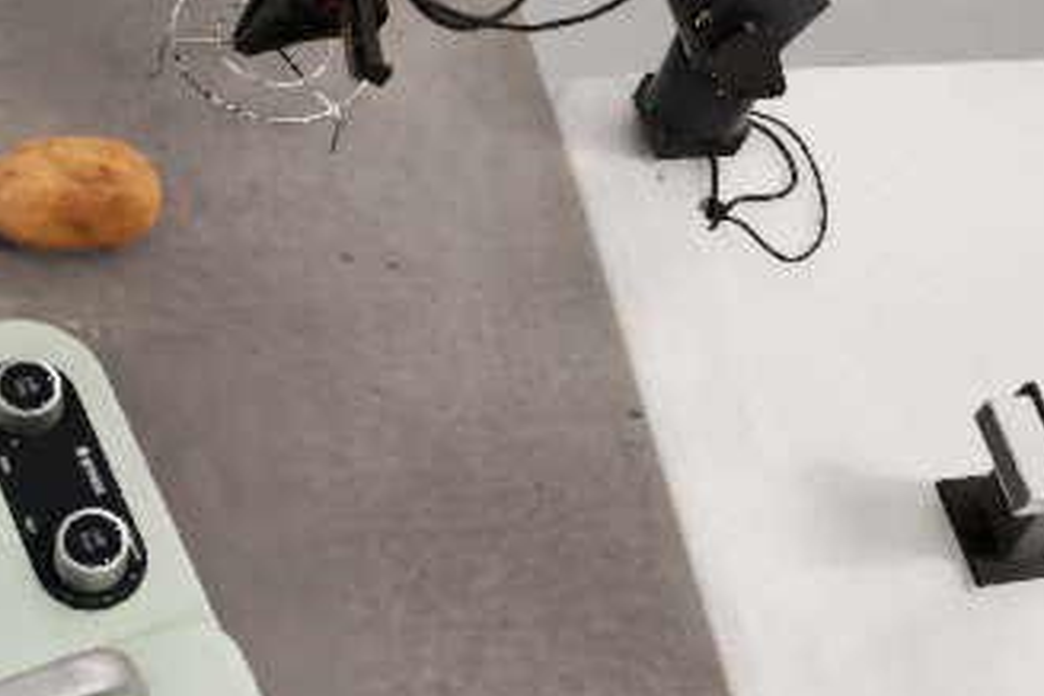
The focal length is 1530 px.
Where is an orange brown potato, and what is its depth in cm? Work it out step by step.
Location: (110, 196)
Edge pixels: (68, 137), (68, 249)
Span in pixels = 249 − 137 = 112 px
Real span ≈ 5.9 cm
Distance from the camera = focal length × real span / span in pixels = 1530 × 5.9 / 112 = 80.6 cm
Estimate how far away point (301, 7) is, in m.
0.789
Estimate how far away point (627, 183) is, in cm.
94.2
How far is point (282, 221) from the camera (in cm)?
87.9
